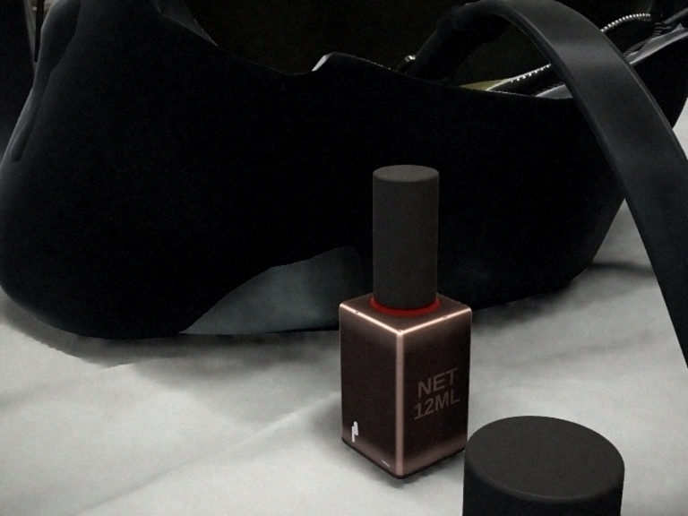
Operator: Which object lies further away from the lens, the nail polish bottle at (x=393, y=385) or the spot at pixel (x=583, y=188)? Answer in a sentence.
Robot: That would be the spot at pixel (x=583, y=188).
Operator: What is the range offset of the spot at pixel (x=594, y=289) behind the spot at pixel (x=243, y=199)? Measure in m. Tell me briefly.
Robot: 0.084 m farther.
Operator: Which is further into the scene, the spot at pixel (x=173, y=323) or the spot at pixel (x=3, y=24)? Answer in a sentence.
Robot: The spot at pixel (x=3, y=24) is farther.
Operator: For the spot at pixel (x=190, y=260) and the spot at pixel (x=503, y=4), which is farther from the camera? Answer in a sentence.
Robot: The spot at pixel (x=190, y=260) is more distant.
